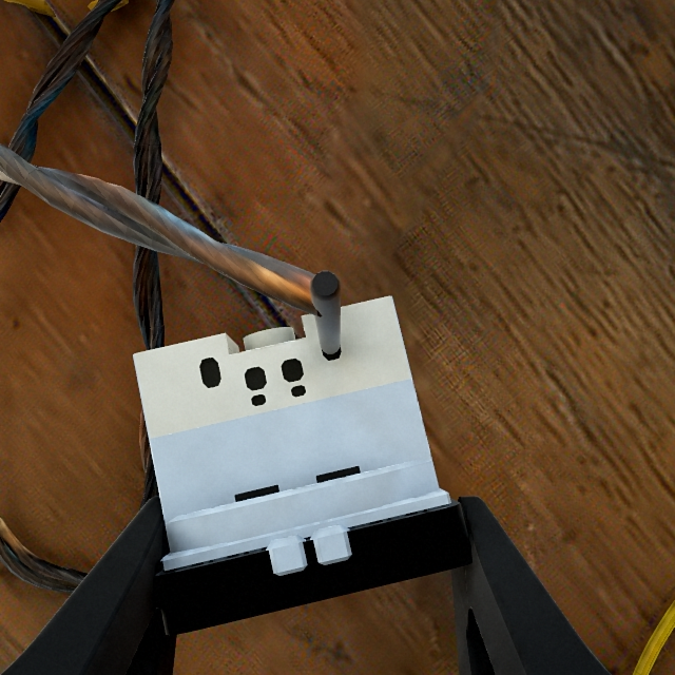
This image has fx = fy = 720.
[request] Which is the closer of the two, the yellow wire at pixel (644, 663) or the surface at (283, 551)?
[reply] surface at (283, 551)
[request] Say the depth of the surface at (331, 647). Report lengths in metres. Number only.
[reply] 0.164
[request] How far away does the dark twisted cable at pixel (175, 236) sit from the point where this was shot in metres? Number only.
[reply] 0.072
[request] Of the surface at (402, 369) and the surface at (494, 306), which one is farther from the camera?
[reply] surface at (494, 306)
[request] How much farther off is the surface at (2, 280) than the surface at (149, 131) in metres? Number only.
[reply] 0.028
